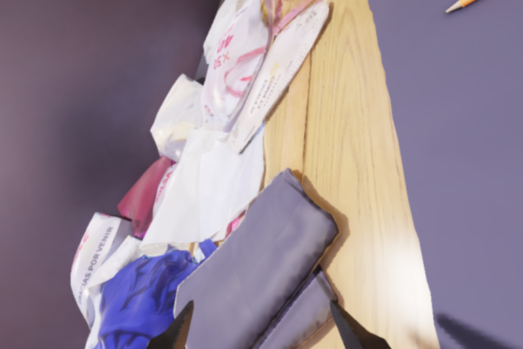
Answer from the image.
I'm aiming for the white pattern paper at (223, 171): left or right from here? Answer: Left.
Determine how far the end effector tips are from point (147, 302). Report lengths in m. Answer: Roughly 0.343 metres.
My fingers need to get to point (462, 122). Left or right, up or down, forward or back, by how much each? Report lengths in m. Answer: 0.169 metres to the right / 0.118 metres up / 0.039 metres forward.
Which of the two, the folded dark grey cloth at (250, 292) or point (252, 203), is closer to the fingers of the gripper? Answer: The folded dark grey cloth at (250, 292).
gripper pushed 0.8 metres where it points... still short of the white pattern paper at (223, 171)? Answer: No.
Measure how far the white pattern paper at (223, 171) sits above or below the gripper's centerline in the wrist view. Report lengths in m. Answer: 0.017 metres up.
